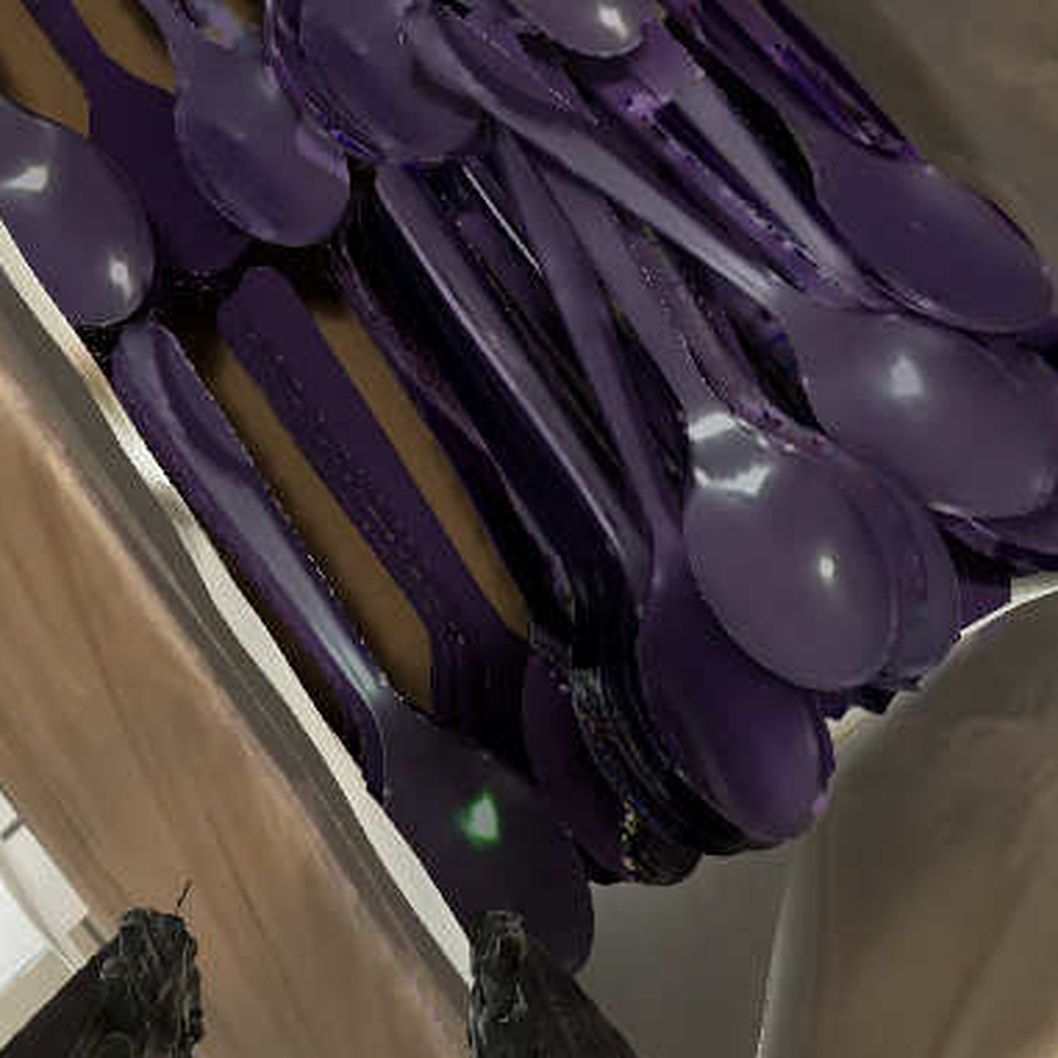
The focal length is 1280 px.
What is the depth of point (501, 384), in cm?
25.4
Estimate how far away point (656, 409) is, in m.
0.26
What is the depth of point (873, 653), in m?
0.22
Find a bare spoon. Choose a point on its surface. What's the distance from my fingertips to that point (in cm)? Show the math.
Where the fingertips would meet: at (328, 989), depth: about 9.5 cm
Bare spoon: at (976, 456), depth: about 24.6 cm
Ahead = object depth - fingertip depth = 24.6 - 9.5 = 15.1 cm
Right of the fingertips: about 12.2 cm
Down from the fingertips: about -4.1 cm
Straight-line distance = sqrt(ahead^2 + right^2 + down^2) = sqrt(15.1^2 + 12.2^2 + (-4.1)^2) = 19.8 cm
